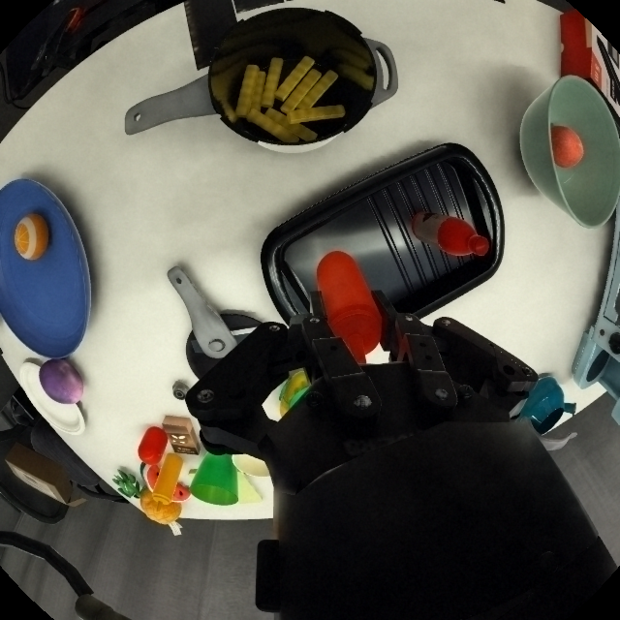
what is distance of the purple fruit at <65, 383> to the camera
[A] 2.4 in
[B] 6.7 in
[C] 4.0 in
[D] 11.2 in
D

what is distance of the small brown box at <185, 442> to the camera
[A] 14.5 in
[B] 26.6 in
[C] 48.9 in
A

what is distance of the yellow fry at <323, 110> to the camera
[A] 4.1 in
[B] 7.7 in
B

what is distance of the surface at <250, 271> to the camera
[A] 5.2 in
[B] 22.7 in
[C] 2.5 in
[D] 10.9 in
D

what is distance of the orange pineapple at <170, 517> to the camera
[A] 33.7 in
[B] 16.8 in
B

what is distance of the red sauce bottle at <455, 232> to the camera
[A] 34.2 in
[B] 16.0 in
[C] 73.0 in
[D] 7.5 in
D

